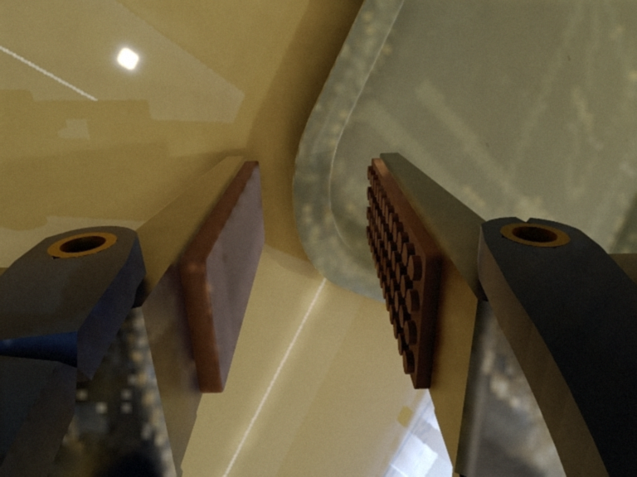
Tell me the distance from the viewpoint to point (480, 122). That's 0.167 metres.
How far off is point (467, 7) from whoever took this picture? Maybe 0.144 metres.
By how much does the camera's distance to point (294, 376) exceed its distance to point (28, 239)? Around 0.060 metres deeper.
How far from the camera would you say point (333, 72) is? Its depth is about 0.100 metres.
